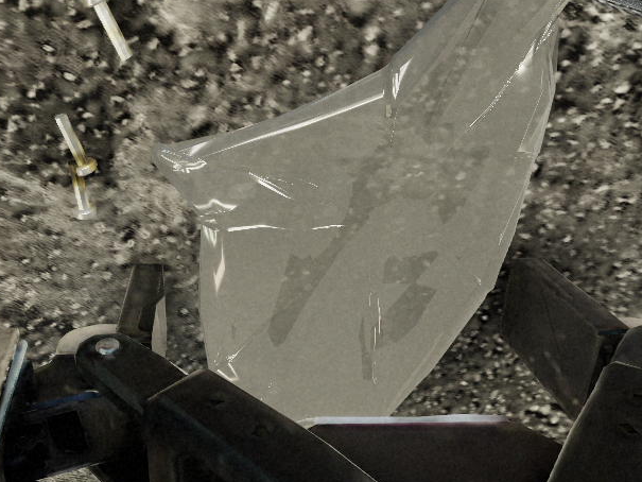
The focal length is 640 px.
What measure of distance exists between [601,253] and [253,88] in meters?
0.098

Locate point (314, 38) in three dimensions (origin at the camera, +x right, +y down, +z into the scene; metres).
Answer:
(-0.002, -0.040, 0.131)

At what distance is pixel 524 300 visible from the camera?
160 millimetres

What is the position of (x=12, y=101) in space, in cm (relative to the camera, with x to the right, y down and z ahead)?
(-6.4, -2.9, 12.5)

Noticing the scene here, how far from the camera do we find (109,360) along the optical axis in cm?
10.5

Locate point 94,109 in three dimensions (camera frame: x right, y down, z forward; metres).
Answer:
(-0.048, -0.028, 0.129)

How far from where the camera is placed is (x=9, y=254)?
14.3 centimetres

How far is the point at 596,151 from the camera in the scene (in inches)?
6.18

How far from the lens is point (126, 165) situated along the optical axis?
0.450ft

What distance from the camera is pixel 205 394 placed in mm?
92

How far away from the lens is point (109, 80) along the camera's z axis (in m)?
0.126

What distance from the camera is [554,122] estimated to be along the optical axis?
151mm

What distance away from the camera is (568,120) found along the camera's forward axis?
0.151 m
